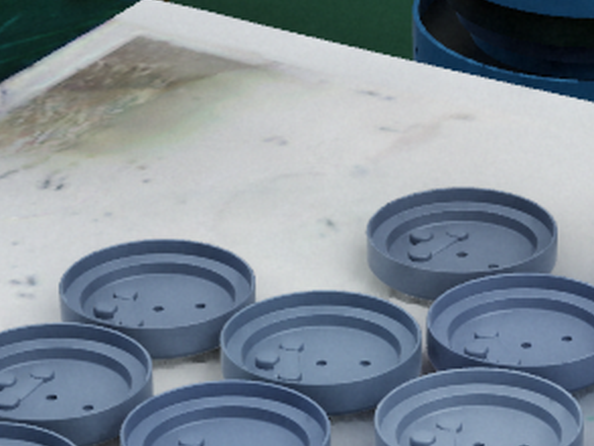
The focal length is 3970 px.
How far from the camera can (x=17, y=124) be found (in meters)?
1.440

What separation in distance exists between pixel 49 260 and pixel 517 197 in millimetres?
160

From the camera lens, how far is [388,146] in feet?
4.644

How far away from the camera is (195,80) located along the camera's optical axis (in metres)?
1.471

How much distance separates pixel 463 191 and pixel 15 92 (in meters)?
0.200

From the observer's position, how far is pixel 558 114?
1437mm

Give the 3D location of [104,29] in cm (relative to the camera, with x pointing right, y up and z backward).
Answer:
(-7.3, 7.4, -151.5)

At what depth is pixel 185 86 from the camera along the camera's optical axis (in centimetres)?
146.7

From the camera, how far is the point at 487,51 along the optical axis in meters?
1.757

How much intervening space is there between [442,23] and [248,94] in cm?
34.4

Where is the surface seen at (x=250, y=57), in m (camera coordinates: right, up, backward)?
(-0.017, 0.062, -1.488)

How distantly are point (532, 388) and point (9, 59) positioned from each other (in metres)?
0.338

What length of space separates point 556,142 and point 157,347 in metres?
0.212

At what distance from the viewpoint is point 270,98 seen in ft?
4.774

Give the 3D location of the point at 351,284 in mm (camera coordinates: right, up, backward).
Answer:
(18, -21, -1320)

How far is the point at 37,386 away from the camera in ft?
4.109

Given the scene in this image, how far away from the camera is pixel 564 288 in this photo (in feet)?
4.237

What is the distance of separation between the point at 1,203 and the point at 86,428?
182 millimetres
